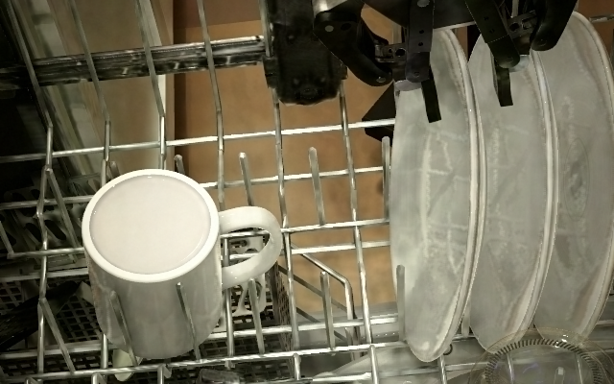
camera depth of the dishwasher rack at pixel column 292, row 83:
96.3 cm
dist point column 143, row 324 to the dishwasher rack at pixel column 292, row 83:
22.5 cm
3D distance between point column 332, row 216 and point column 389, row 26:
31.0 cm
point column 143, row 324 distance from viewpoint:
82.9 cm
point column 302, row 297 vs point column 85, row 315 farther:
point column 302, row 297
